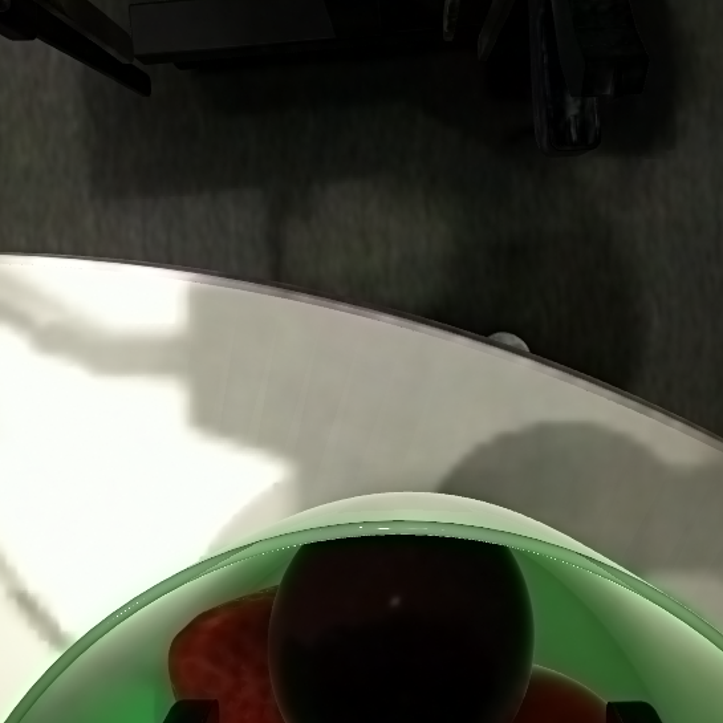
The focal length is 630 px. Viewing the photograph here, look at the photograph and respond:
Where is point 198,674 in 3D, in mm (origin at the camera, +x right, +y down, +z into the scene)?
(-34, 66, 150)

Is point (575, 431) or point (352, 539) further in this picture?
point (575, 431)

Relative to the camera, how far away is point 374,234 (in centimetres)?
90.0

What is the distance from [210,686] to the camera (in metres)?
0.150

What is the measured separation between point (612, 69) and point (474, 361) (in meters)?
0.087

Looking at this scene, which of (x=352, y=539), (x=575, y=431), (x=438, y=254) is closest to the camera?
(x=352, y=539)

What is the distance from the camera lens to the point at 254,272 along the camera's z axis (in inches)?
36.33

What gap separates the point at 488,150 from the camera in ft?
2.852

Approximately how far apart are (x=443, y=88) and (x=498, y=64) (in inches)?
3.40

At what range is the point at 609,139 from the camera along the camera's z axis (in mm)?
852

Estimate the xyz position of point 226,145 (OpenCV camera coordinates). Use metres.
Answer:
(-0.194, -0.320, 0.902)

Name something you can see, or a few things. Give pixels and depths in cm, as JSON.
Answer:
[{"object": "dark fruit", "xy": [397, 653], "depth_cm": 11.2}]

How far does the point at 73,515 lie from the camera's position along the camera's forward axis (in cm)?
19.6

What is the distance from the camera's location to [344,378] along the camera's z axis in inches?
7.23

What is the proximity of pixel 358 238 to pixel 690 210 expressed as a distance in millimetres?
482

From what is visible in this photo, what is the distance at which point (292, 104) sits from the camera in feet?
2.906

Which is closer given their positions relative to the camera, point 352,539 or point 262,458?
point 352,539

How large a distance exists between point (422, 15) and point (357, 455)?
0.732 meters
